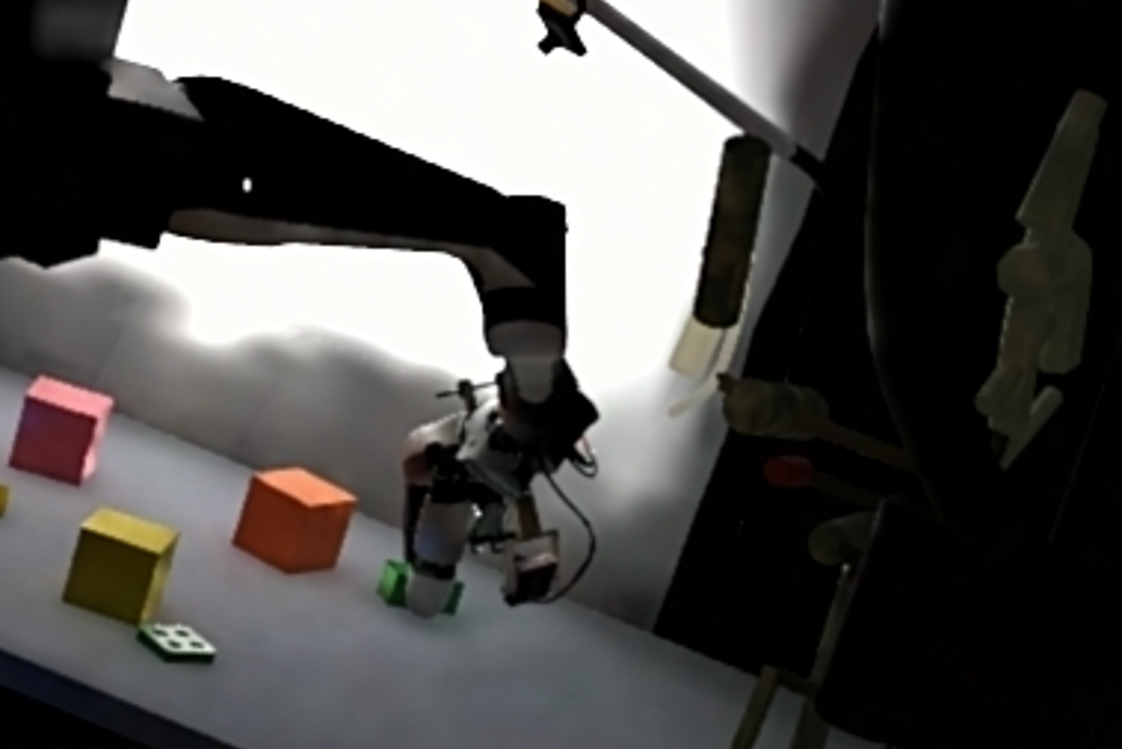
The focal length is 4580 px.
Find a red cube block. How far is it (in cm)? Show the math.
Location: (45, 427)
Edges: (46, 476), (72, 388)
Size in pixels = √((72 − 46)² + (476 − 388)²) = 92 px
Real size ≈ 7.3 cm
Depth = focal length × real size ÷ size in pixels = 4580 × 7.3 ÷ 92 = 363.4 cm
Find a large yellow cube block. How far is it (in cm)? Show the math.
Location: (111, 552)
Edges: (105, 615), (135, 518)
Size in pixels = √((135 − 105)² + (615 − 518)²) = 102 px
Real size ≈ 7.6 cm
Depth = focal length × real size ÷ size in pixels = 4580 × 7.6 ÷ 102 = 341.3 cm
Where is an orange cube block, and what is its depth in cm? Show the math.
Location: (282, 510)
Edges: (243, 507), (345, 537)
Size in pixels = √((345 − 243)² + (537 − 507)²) = 106 px
Real size ≈ 8.3 cm
Depth = focal length × real size ÷ size in pixels = 4580 × 8.3 ÷ 106 = 358.6 cm
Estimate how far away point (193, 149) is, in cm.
277.9
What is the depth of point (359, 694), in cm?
327.7
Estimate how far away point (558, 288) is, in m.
3.014
